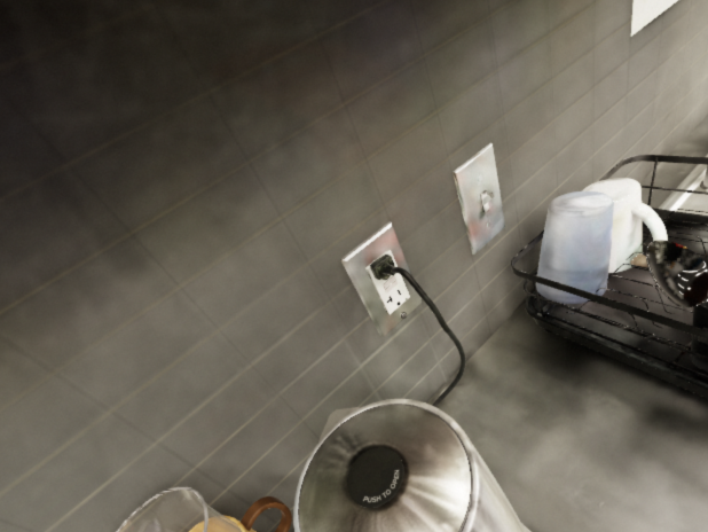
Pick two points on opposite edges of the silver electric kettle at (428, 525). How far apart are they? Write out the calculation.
Physical size ≈ 15.5 cm
Edge pixels: (294, 525), (522, 525)
Size in the image = 522 − 294 = 228 px
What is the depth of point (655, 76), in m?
0.614
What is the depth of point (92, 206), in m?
0.235
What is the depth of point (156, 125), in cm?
24.0
